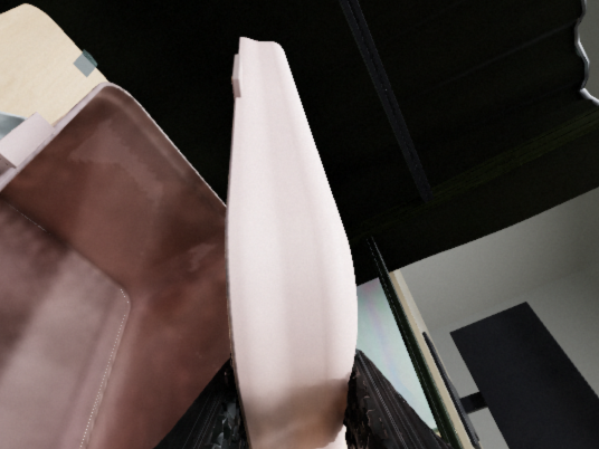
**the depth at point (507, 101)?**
1.542 meters

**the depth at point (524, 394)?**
1.521 meters

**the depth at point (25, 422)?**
0.214 meters

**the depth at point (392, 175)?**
1.814 meters

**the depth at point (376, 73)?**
1.194 meters

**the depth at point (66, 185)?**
0.269 meters

